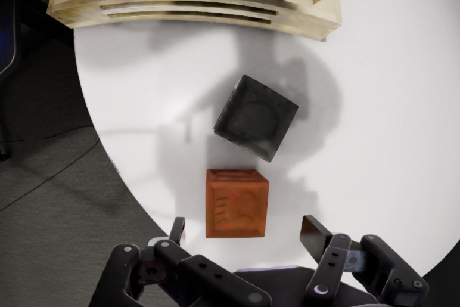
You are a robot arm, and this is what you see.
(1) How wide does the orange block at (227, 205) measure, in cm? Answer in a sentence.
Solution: A grasp on the orange block at (227, 205) requires a jaw opening of about 5.4 centimeters.
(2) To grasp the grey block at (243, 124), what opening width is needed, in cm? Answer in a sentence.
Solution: To grasp the grey block at (243, 124), the gripper must open about 5.5 centimeters.
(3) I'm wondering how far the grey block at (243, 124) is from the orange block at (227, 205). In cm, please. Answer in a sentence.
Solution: The segment joining the orange block at (227, 205) and the grey block at (243, 124) has a length of 7.0 centimeters.
